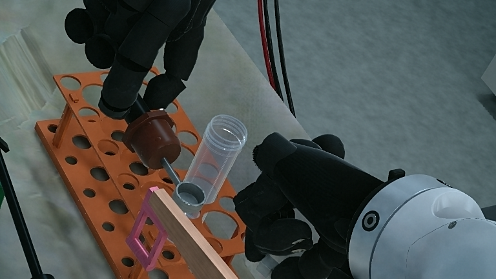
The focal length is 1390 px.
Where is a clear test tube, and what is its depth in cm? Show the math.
Location: (217, 166)
Endpoints: (197, 149), (231, 166)
Span in pixels = √((231 - 197)² + (166 - 149)²) = 38 px
Physical span ≈ 2.9 cm
Depth = focal length · physical span / span in pixels = 1390 · 2.9 / 38 = 106.1 cm
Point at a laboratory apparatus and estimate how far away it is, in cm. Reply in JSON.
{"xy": [35, 272], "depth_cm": 74.2}
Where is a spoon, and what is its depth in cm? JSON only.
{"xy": [161, 154], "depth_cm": 94.4}
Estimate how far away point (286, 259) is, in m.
0.942
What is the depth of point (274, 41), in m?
2.670
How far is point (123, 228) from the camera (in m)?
1.090
